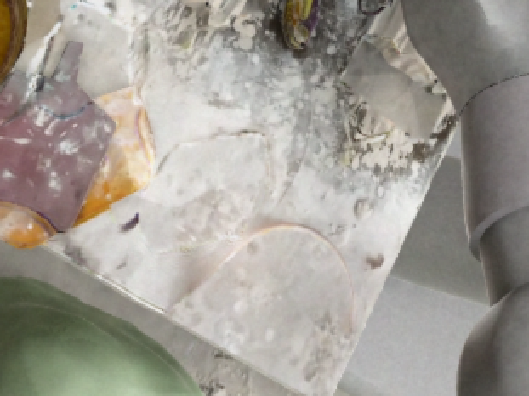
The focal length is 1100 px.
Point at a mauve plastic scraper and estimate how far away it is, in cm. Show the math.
Location: (38, 124)
Endpoints: (10, 201), (79, 63)
Size in pixels = √((79 - 10)² + (201 - 63)²) = 154 px
True size ≈ 13.6 cm
Distance = focal length · true size / size in pixels = 1100 · 13.6 / 154 = 97.1 cm
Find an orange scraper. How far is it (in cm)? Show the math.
Location: (119, 165)
Endpoints: (113, 203), (129, 85)
Size in pixels = √((129 - 113)² + (203 - 85)²) = 119 px
True size ≈ 10.7 cm
Distance = focal length · true size / size in pixels = 1100 · 10.7 / 119 = 98.9 cm
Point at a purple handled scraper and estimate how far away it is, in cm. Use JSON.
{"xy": [298, 31], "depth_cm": 102.0}
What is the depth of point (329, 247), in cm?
102.7
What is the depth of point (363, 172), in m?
1.05
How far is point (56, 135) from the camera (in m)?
0.94
